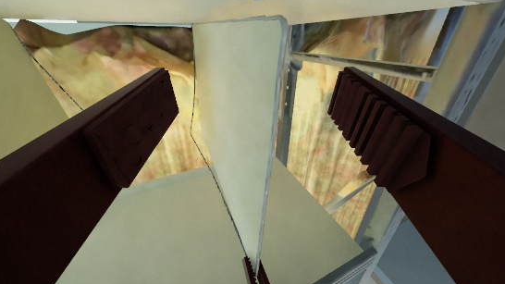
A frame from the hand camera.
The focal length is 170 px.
Query: camera to the spot at pixel 258,44 distance pls
Options: 24.8 cm | 13.2 cm | 46.6 cm | 7.0 cm
Result: 13.2 cm
Query: How far does the spot at pixel 258,44 sit to either side of the jaws?
Result: Right by 0.4 cm.
Query: teleop check: sideways distance from claw to the spot at pixel 498,41?
Options: left by 28.3 cm | right by 28.3 cm
Result: right by 28.3 cm
Query: How far must I push the gripper forward so the fingertips line up with the spot at pixel 498,41?
Options: 25.6 cm | 15.2 cm
Result: 15.2 cm
